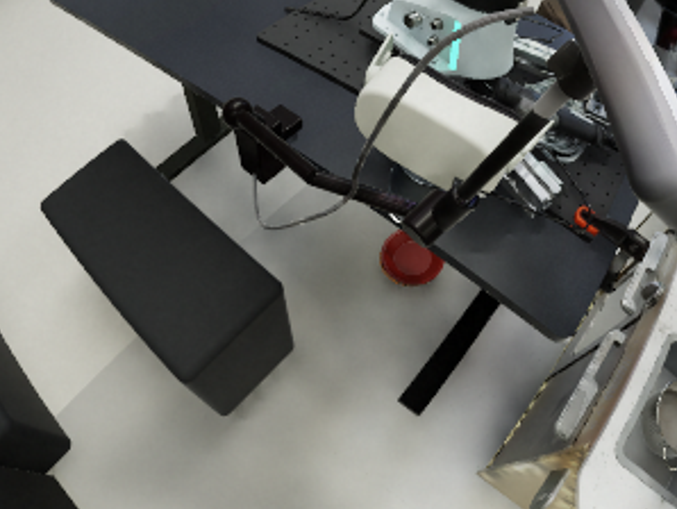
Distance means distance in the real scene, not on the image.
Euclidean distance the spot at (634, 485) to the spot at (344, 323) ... 83.5cm
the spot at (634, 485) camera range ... 54.2cm
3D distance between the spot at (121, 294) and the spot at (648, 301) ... 98.3cm
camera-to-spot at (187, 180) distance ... 146.8cm
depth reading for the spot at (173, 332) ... 82.9cm
